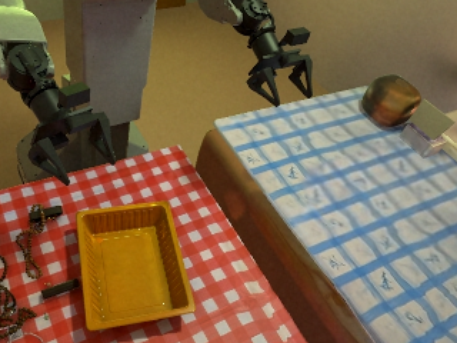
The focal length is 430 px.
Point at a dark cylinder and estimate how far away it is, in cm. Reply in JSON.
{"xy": [59, 290], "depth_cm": 84.8}
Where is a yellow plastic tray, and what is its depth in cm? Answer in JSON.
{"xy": [122, 257], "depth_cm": 92.5}
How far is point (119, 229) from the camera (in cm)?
96.7
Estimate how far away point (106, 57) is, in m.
1.065
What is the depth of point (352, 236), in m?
1.352
